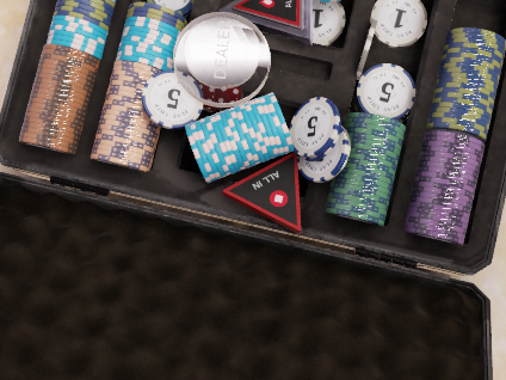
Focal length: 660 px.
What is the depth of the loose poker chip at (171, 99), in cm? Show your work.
Physical size ≈ 2.9 cm
Edge pixels: (150, 118), (184, 89)
Apparent size = sqrt((184 - 150)^2 + (118 - 89)^2) = 45 px
Depth = focal length * physical size / apparent size = 660 * 2.9 / 45 = 42.5 cm
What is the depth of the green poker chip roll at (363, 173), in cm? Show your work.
Physical size ≈ 6.7 cm
Edge pixels: (353, 219), (378, 114)
Apparent size = sqrt((378 - 353)^2 + (219 - 114)^2) = 108 px
Depth = focal length * physical size / apparent size = 660 * 6.7 / 108 = 40.9 cm
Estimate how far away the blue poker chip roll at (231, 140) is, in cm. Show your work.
Physical size ≈ 5.9 cm
Edge pixels: (194, 155), (284, 120)
Apparent size = sqrt((284 - 194)^2 + (155 - 120)^2) = 97 px
Depth = focal length * physical size / apparent size = 660 * 5.9 / 97 = 40.1 cm
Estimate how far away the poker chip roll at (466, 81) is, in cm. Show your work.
Physical size ≈ 3.7 cm
Edge pixels: (438, 76), (496, 88)
Apparent size = sqrt((496 - 438)^2 + (88 - 76)^2) = 59 px
Depth = focal length * physical size / apparent size = 660 * 3.7 / 59 = 41.4 cm
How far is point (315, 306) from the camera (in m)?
0.401
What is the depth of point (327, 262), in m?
0.421
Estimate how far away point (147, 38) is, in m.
0.425
